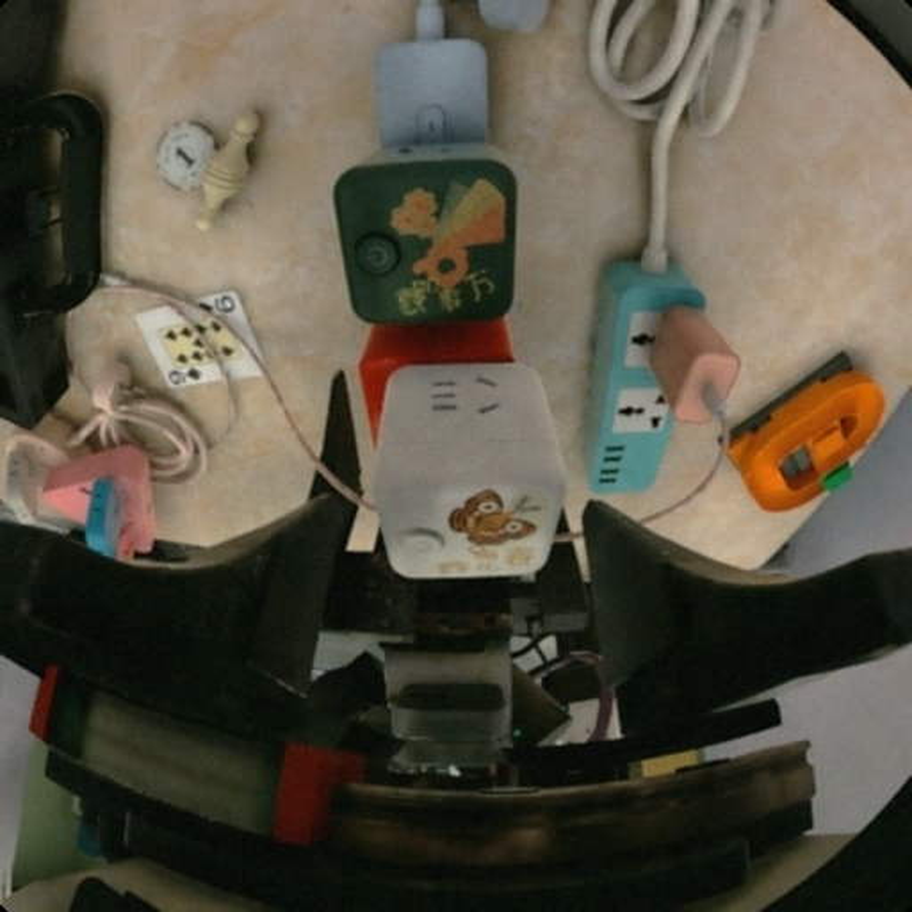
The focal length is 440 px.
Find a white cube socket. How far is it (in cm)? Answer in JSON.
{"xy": [494, 442], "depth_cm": 12.7}
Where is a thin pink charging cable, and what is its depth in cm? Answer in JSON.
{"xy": [116, 278], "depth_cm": 20.4}
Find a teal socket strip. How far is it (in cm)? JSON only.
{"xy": [620, 373], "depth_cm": 22.7}
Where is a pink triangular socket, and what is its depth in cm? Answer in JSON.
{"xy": [65, 494], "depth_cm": 28.5}
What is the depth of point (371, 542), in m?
0.416
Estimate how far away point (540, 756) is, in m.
0.065
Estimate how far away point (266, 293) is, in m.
0.228
